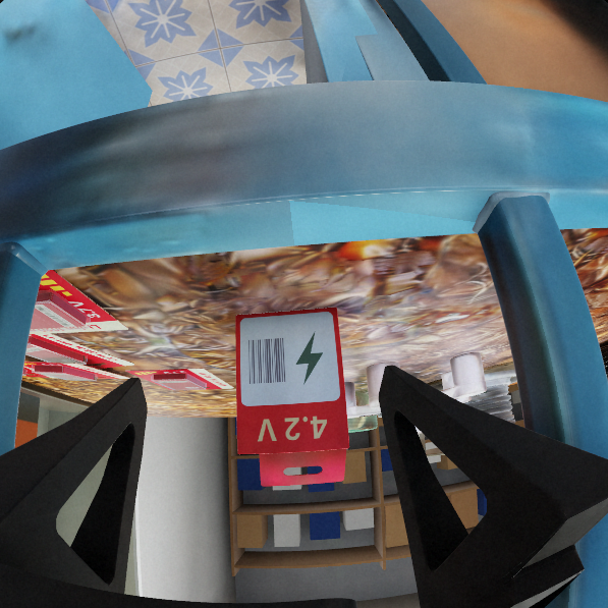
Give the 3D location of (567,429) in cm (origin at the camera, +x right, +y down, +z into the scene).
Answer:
(7.0, 3.3, 7.8)

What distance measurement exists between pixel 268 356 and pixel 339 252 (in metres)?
0.074

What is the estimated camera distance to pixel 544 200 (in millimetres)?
105

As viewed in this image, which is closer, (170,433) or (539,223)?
(539,223)

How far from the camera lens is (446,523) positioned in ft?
0.285

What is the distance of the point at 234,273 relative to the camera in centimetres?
15.8

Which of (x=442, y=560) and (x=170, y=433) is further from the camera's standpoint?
(x=170, y=433)

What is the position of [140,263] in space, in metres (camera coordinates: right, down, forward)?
(-0.067, -0.016, 0.142)

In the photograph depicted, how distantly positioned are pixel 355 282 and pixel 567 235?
0.356ft

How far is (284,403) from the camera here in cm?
18.4

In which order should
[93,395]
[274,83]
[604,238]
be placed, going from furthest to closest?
1. [274,83]
2. [93,395]
3. [604,238]

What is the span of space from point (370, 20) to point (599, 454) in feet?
0.698

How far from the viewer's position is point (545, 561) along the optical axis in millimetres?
51

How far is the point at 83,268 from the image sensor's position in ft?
0.463

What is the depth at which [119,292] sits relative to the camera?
0.166 meters

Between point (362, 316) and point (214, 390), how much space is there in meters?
0.274

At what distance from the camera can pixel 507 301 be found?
0.107 meters
